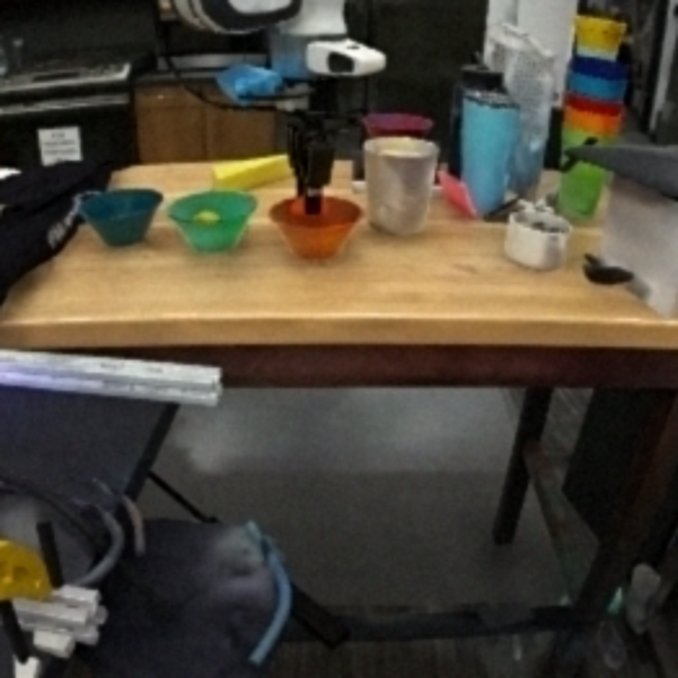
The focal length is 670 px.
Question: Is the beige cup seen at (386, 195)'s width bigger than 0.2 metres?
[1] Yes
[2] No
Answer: 2

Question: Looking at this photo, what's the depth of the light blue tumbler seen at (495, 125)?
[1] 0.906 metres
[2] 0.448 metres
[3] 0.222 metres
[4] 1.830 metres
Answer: 1

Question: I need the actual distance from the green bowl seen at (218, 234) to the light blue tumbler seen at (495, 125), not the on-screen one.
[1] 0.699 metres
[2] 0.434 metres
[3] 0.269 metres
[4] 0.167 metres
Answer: 2

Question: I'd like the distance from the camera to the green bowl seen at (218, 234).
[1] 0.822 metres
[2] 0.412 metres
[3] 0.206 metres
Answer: 1

